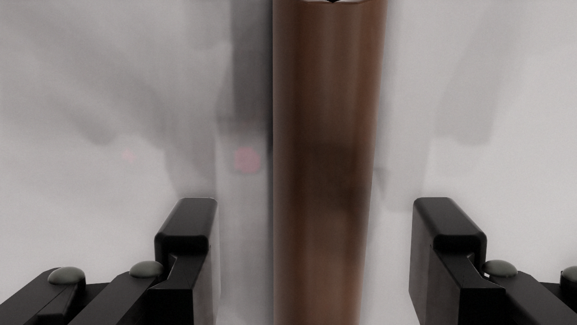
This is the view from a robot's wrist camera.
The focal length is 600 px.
> Looking down from my wrist, is pixel x=517, y=125 off to my left? Answer yes or no.
No.
> Pixel x=487, y=213: still ahead of the fingertips after they advance 4 centimetres in the direction they face? Answer yes or no.
No.
> Please state the horizontal and vertical adjustment that aligns the gripper's axis with pixel x=487, y=213.
Right 3.6 centimetres; up 0.0 centimetres.
> How far must I push the gripper forward so the fingertips line up with pixel x=254, y=232?
2.0 centimetres.
> What's the along-axis gap between the gripper tips and pixel x=517, y=125?
1.3 centimetres.
> lateral delta fingertips to pixel x=254, y=232
Left 1.2 centimetres.
> on the wrist cam picture how far up or down is pixel x=517, y=125 from where the fingers aim
Up 1.9 centimetres.
